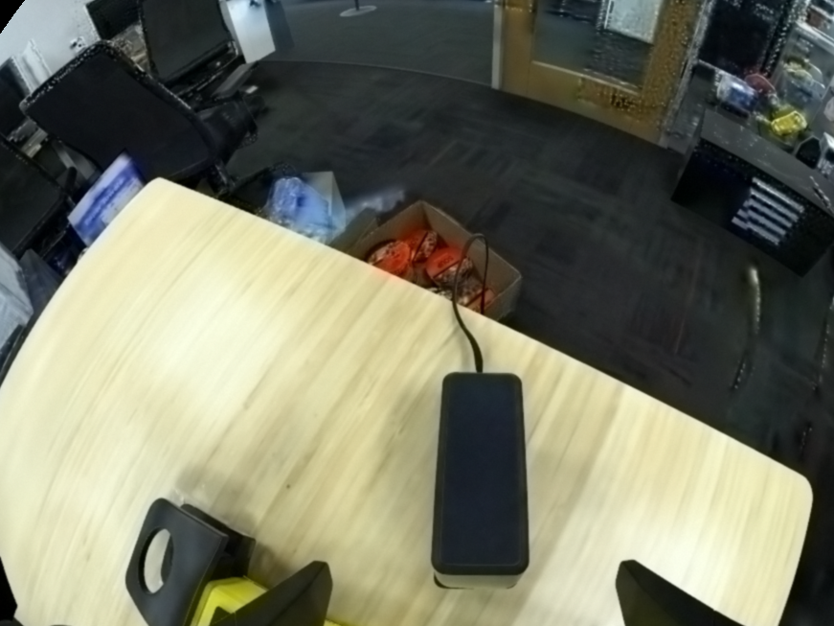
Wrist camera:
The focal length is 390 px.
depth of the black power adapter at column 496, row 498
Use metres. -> Estimated at 0.116 metres.
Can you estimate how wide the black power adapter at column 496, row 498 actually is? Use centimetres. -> Maybe 2.9 centimetres.
